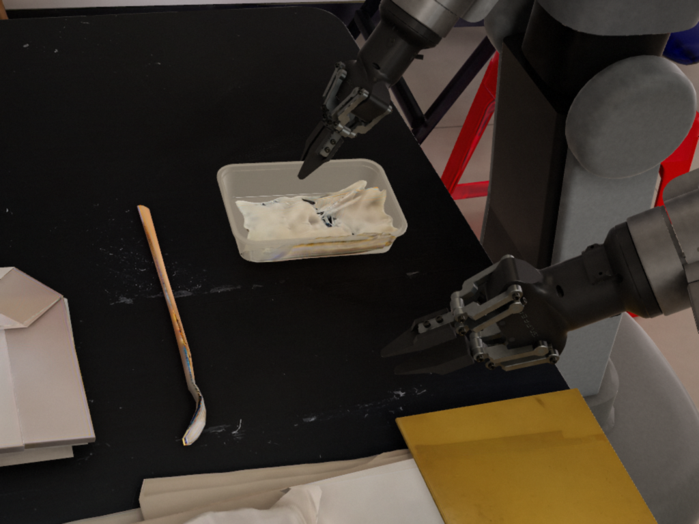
Q: Would you say point (209, 239) sits under 0.7 m away from the camera?
(A) No (B) Yes
A: A
Q: Along the camera's viewing axis, how much farther is point (521, 71) than the brush at (187, 365)?
(A) 0.32 m (B) 0.68 m
A: A
Q: How far is the brush at (187, 365) located from the translucent rectangular plastic container at (372, 217)?
(A) 0.55 m (B) 0.13 m (C) 0.27 m
A: C
Q: Does point (489, 89) or point (386, 6) sit farther from the camera?
(A) point (489, 89) (B) point (386, 6)
A: A
